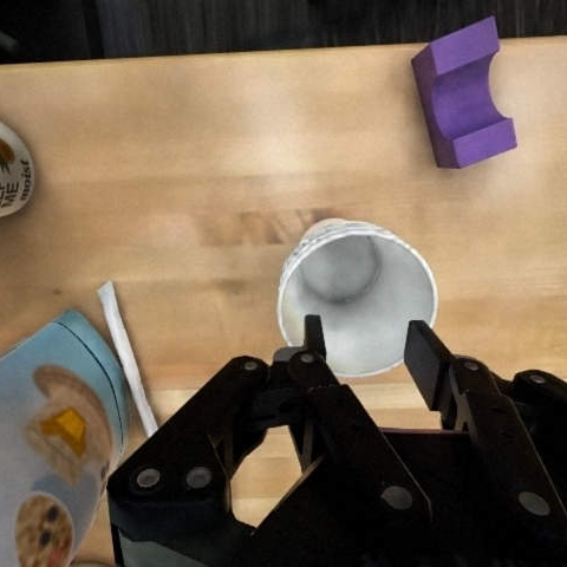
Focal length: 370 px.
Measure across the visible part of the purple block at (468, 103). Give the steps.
True span ≈ 7.5 cm
Endpoints: (451, 33), (482, 160)
Apparent span = √((482 − 451)² + (160 − 33)²) = 131 px
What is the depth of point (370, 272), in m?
0.263
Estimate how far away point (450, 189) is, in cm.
27.6
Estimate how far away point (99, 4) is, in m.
1.110
